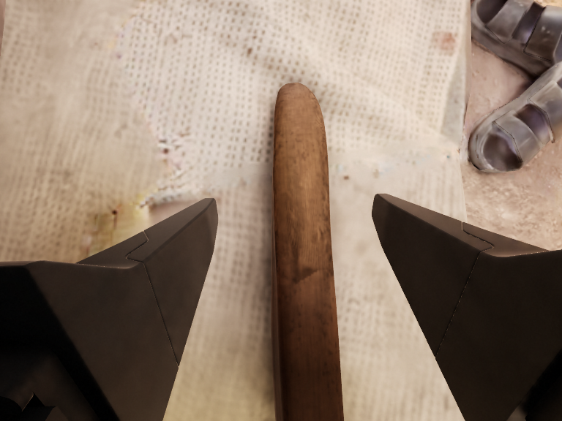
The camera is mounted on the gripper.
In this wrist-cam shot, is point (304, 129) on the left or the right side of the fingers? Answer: right
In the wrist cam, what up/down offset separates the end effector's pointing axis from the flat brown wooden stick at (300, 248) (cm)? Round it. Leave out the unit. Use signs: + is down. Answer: 4
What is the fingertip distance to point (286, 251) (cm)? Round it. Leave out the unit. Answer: 4
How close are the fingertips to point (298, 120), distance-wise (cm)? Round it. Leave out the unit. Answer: 8
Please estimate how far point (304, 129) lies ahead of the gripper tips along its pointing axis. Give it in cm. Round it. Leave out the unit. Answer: 7
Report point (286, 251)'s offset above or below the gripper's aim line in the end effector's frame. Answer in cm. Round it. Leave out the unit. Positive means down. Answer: 4
